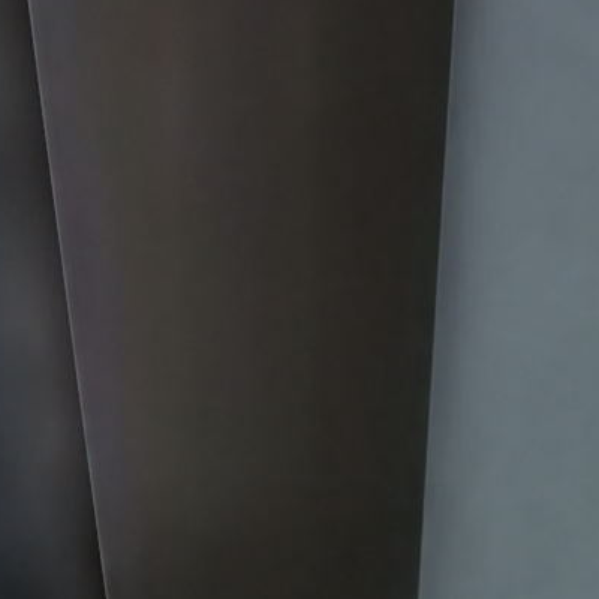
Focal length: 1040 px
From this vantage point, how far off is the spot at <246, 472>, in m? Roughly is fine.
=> 0.07 m
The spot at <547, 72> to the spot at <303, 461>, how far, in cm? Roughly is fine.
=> 3 cm
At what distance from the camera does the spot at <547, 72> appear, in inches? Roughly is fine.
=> 3 in
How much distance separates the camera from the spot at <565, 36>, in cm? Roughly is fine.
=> 8 cm
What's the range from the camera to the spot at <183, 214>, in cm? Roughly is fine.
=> 6 cm
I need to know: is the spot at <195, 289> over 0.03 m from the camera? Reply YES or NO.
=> YES
